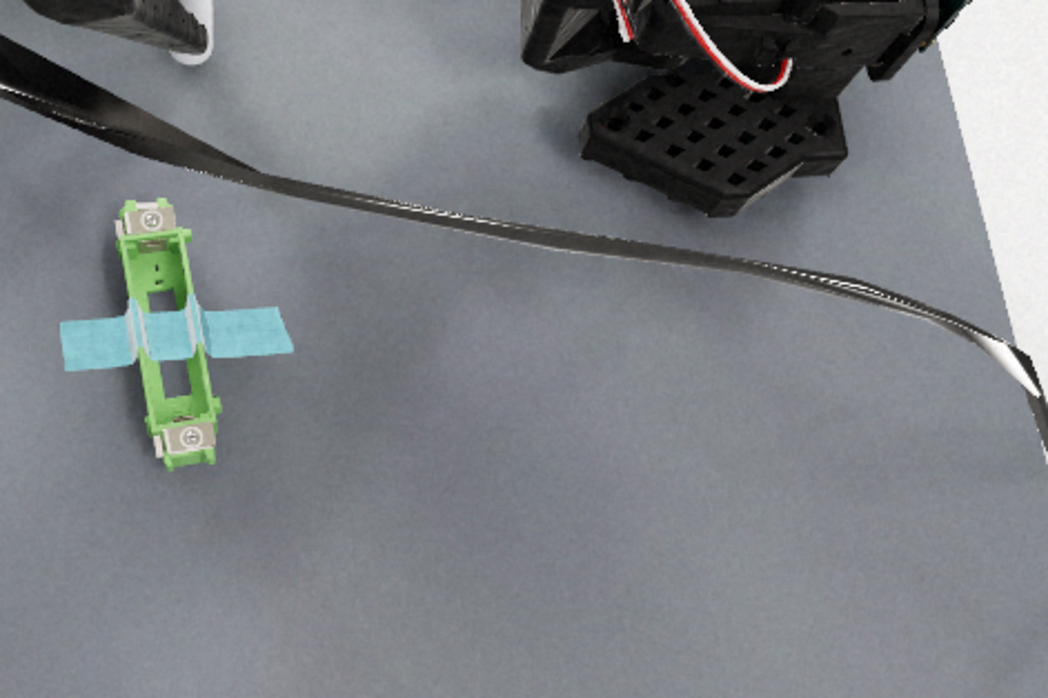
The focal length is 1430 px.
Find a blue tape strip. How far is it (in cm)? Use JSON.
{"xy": [172, 336], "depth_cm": 44.4}
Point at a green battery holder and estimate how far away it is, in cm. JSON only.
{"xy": [154, 243], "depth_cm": 44.2}
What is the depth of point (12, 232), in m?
0.448
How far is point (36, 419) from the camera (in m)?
0.433
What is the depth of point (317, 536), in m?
0.436
